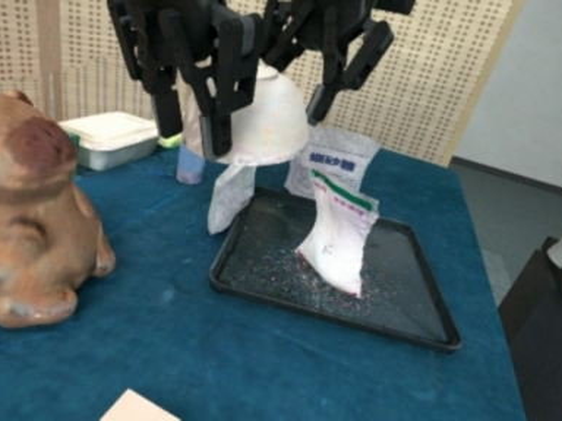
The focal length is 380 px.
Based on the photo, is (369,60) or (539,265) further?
(539,265)

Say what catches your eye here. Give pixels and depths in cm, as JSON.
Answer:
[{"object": "brown capybara figurine", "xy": [24, 162], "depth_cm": 27.1}, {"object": "lidded food box", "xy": [130, 152], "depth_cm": 64.9}, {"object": "white bag", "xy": [240, 192], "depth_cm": 50.2}]

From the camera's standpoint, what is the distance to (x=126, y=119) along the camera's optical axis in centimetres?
69.6

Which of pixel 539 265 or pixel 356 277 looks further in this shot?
pixel 539 265

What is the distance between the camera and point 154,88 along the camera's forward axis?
289mm

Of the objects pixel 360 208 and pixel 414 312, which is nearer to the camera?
pixel 360 208

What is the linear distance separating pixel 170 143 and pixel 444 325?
57.8 centimetres

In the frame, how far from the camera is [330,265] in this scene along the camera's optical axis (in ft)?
1.479

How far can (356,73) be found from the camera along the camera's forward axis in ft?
1.124

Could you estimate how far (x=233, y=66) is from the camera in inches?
8.72

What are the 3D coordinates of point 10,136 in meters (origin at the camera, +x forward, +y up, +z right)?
(0.270, 0.055, -0.202)

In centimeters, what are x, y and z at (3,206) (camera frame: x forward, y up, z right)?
(28.0, 0.3, -21.5)

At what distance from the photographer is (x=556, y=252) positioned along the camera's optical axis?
659 millimetres

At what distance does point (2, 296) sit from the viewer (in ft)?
0.950

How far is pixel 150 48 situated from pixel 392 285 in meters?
0.405

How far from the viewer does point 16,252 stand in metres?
0.289

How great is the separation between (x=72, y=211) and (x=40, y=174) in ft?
0.203

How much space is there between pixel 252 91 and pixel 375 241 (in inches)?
16.29
